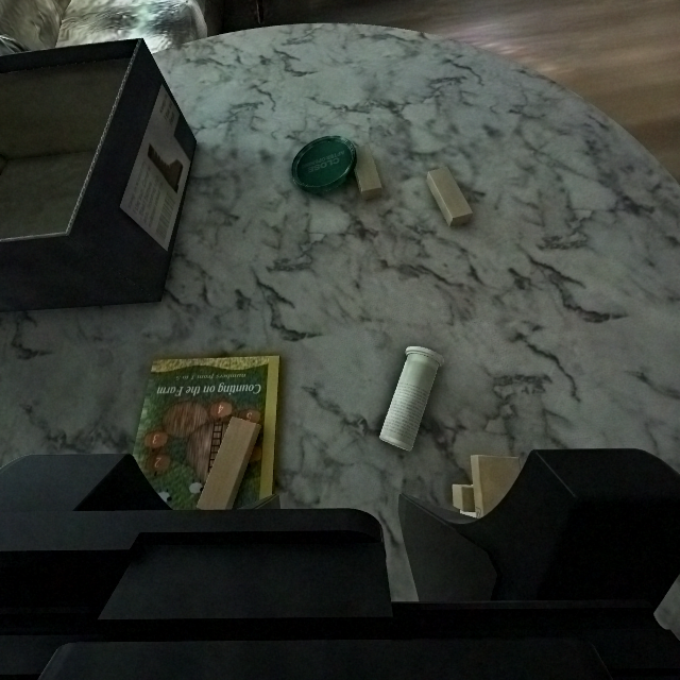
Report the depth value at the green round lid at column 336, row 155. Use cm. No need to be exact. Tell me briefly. Maybe 40 centimeters.
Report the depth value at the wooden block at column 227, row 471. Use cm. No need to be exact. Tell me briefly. Maybe 26 centimeters.
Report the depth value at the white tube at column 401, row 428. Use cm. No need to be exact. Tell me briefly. Maybe 26 centimeters.
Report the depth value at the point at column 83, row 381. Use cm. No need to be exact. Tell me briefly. Maybe 33 centimeters.
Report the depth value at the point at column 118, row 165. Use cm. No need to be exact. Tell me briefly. Maybe 30 centimeters.
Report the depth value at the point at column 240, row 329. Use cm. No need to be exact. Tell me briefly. Maybe 34 centimeters.
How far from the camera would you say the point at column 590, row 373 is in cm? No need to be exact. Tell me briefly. 29 centimeters.
